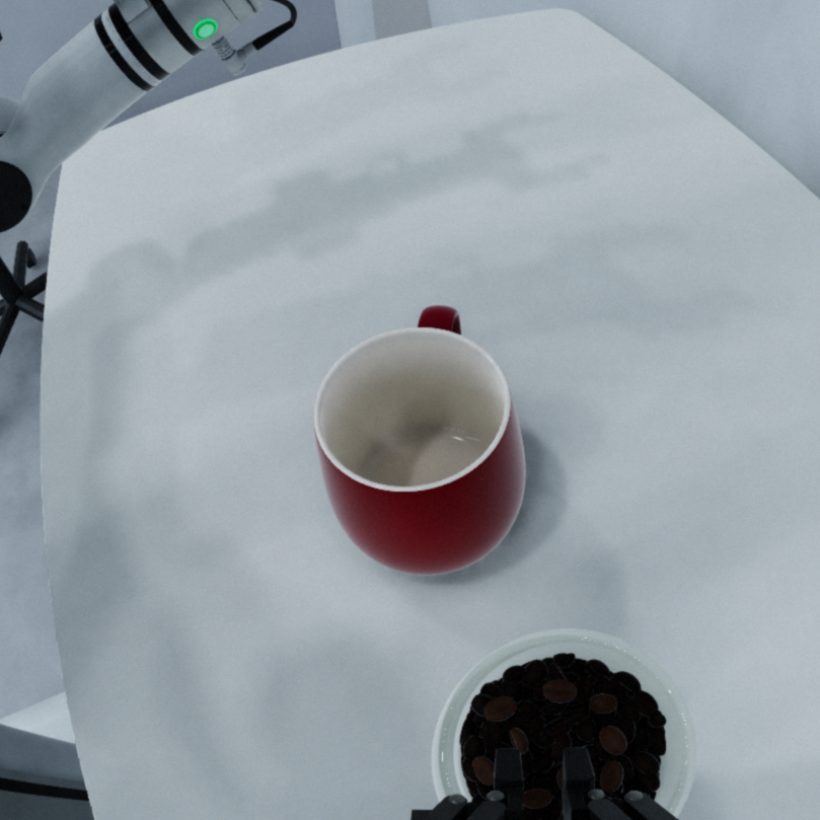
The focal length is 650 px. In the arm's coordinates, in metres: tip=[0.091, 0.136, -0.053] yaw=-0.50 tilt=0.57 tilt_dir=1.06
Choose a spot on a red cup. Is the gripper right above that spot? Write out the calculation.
Red cup: at (385, 415)
Going straight down, the gripper lands at: (536, 775)
Gap right in the picture ≈ -0.071 m
Gap up in the picture ≈ 0.171 m
Picture right, in the arm's axes = (cos(yaw), sin(yaw)) = (cos(-0.50), sin(-0.50)) = (0.878, -0.479)
Picture up, in the arm's axes = (-sin(yaw), cos(yaw)) = (0.479, 0.878)
Move = gap right × picture right + gap up × picture up = -0.071 × (0.878, -0.479) + 0.171 × (0.479, 0.878) = (0.020, 0.184) m
New position = tip + move = (0.091, 0.136) + (0.020, 0.184) = (0.111, 0.320) m
Length of the move = √(0.020² + 0.184²) = 0.185 m
Lined up (within 0.02 m)? 0.185 ≥ 0.02, so no
